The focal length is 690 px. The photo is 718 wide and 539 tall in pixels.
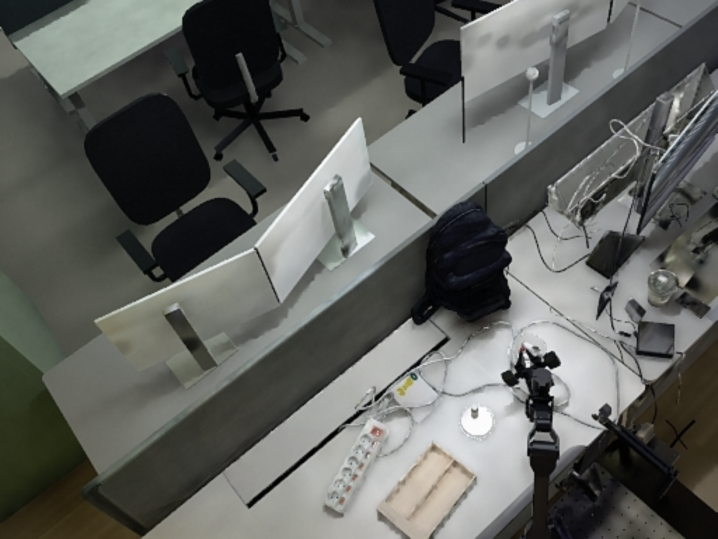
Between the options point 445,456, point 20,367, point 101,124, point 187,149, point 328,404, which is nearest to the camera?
point 445,456

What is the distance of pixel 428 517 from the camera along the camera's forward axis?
2167mm

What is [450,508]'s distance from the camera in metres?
2.148

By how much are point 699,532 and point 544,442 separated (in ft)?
1.981

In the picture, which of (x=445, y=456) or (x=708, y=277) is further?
(x=708, y=277)

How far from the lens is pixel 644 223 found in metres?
2.527

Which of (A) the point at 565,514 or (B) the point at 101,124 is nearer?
(A) the point at 565,514

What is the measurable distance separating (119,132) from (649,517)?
8.052ft

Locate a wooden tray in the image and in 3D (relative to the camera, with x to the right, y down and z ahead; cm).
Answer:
[429,493], at (22.5, 71.0, 219.8)

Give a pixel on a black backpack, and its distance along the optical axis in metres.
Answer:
(474, 280), 2.268 metres

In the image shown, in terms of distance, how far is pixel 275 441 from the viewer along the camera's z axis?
2.385 meters

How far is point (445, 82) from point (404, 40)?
401 millimetres

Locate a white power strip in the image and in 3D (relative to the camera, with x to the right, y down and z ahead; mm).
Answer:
(362, 458), at (11, 616, 2262)

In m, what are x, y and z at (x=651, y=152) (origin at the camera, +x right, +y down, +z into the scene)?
(1.095, -0.439, 2.594)

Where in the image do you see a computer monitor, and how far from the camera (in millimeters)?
(669,174), 2422 millimeters

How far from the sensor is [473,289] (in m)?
2.371

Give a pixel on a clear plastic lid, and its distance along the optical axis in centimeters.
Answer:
[480,426], 230.8 centimeters

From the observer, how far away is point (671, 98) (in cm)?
245.0

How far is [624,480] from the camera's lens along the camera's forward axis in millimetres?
2139

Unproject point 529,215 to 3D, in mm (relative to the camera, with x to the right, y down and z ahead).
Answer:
(672, -213, 2731)

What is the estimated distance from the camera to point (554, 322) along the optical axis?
2485mm

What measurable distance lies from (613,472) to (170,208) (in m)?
2.216
